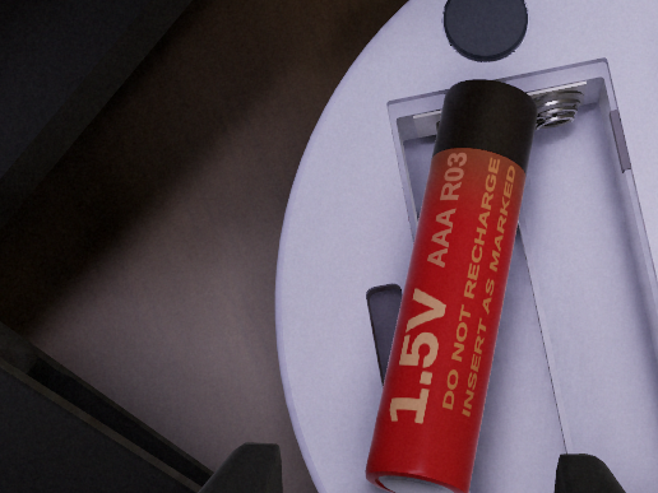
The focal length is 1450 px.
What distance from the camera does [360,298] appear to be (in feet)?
0.496

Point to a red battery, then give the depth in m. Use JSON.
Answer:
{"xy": [438, 436], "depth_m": 0.136}

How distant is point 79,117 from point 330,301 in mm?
40

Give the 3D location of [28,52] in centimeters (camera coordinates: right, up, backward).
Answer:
(-3.2, 2.1, -15.7)

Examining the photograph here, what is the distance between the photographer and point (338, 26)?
0.199 metres

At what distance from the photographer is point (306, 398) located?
0.493 feet

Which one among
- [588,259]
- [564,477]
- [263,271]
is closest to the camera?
[564,477]

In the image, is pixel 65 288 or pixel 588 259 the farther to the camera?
pixel 65 288

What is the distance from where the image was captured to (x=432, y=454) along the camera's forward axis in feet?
0.446

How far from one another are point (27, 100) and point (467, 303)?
2.07 inches

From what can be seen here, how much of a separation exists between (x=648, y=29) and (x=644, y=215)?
0.020 metres

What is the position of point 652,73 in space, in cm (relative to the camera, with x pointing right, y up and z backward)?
(3.4, 1.8, -15.2)

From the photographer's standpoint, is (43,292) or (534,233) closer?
(534,233)

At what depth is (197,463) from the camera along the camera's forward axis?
0.157 m

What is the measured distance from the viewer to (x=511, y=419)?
158 mm

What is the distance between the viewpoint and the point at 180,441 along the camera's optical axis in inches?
7.54

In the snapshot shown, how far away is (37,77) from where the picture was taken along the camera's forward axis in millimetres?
157

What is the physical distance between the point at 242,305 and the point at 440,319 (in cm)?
5.7
